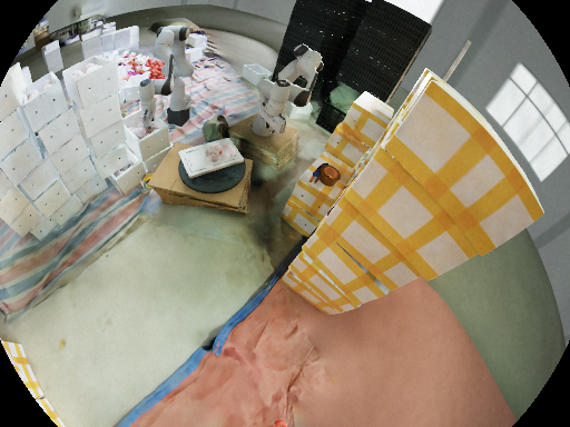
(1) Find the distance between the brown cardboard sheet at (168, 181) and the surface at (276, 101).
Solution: Approx. 0.70m
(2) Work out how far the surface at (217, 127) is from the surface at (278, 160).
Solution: Approx. 0.53m
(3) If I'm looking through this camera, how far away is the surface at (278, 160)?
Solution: Approx. 1.47m
